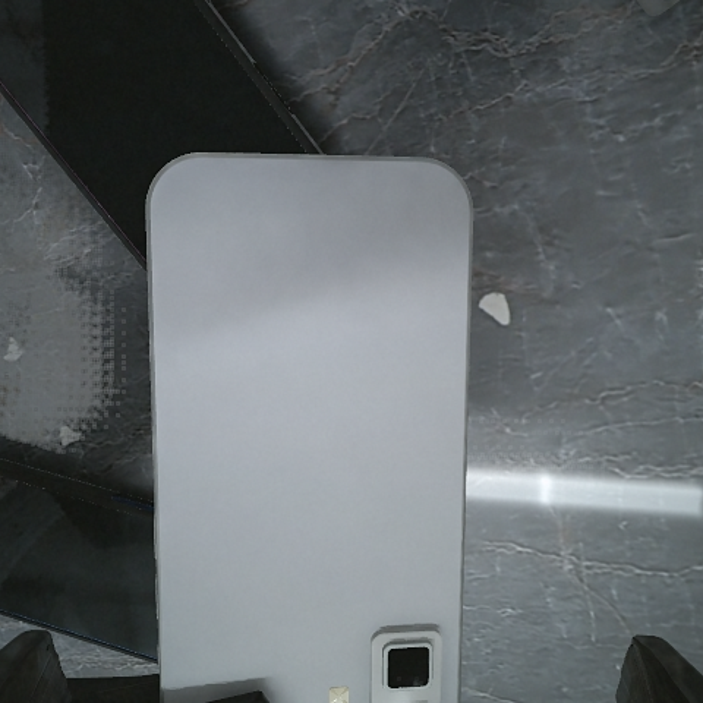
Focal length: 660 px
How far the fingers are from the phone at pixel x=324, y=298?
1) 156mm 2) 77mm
2) 77mm
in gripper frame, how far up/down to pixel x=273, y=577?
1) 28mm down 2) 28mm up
1) 28mm down
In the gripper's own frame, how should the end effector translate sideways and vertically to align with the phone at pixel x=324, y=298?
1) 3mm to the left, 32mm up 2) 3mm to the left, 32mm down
1) 3mm to the left, 32mm up
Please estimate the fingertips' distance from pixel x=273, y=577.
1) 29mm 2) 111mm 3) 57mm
3) 57mm
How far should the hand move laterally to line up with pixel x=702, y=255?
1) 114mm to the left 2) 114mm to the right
2) 114mm to the right
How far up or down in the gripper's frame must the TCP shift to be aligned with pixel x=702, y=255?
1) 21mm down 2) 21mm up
2) 21mm up
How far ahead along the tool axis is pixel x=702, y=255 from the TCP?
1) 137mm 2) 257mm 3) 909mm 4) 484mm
1) 137mm
